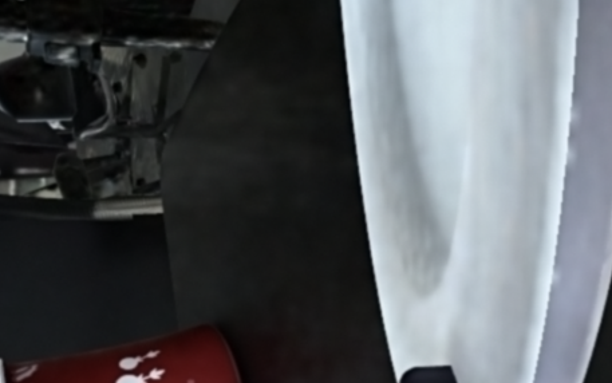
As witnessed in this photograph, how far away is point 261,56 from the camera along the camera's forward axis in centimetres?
29.3

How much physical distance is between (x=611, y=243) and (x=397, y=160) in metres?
0.130

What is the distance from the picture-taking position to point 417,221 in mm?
154

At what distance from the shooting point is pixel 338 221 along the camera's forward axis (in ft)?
0.787

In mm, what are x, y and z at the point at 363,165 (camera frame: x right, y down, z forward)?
(16, -7, 194)

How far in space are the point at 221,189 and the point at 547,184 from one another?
12.39 inches

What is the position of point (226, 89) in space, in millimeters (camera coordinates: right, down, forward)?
(-35, -47, 335)

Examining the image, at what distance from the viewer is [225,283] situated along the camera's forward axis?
13.93 inches

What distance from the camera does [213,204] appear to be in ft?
1.194

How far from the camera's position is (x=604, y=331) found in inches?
5.41

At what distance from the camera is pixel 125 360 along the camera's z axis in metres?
0.337

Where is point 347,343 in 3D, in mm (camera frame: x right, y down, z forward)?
(14, 49, 240)

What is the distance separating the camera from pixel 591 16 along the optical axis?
34 millimetres

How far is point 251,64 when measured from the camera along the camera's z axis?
0.304 m
